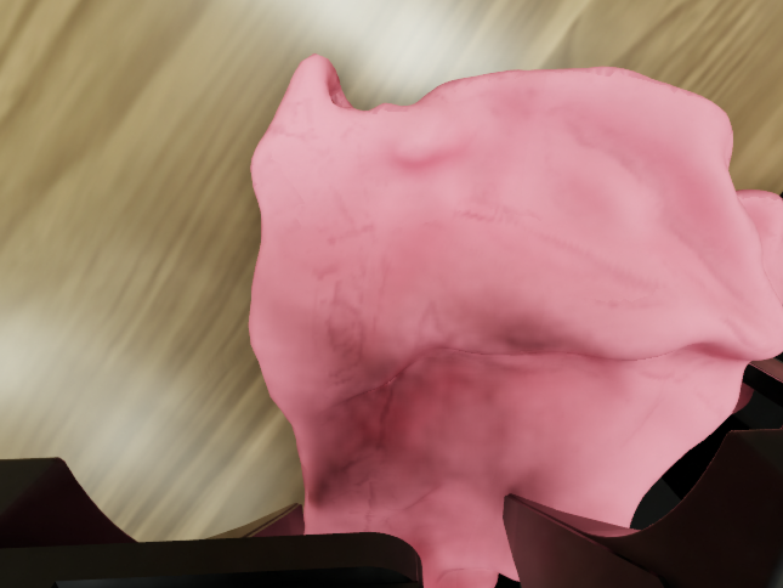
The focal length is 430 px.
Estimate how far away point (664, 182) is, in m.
0.119
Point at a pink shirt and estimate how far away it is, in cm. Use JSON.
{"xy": [535, 322], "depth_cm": 11.3}
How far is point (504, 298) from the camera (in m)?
0.116
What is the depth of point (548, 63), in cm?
15.0
